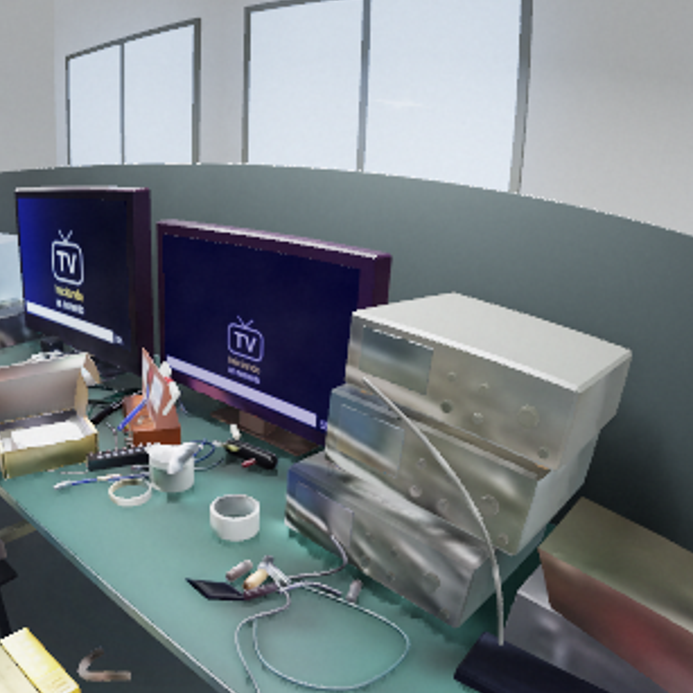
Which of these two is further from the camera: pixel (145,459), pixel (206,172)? pixel (206,172)
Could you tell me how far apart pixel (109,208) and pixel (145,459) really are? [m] 0.67m
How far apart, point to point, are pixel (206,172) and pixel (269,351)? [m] 0.63m
